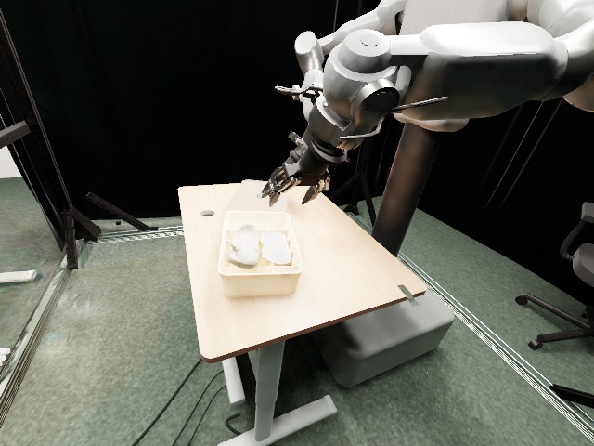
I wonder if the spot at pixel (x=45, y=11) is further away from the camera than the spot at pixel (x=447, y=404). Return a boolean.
True
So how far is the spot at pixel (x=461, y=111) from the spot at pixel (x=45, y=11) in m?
Approx. 2.034 m.
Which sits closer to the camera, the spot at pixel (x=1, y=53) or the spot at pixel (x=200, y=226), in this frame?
The spot at pixel (x=200, y=226).
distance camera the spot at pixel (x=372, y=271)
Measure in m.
Approx. 0.745 m.
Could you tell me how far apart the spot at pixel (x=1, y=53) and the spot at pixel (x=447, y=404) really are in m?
Approx. 2.425 m.
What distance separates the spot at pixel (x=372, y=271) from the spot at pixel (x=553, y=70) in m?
Approx. 0.547 m.
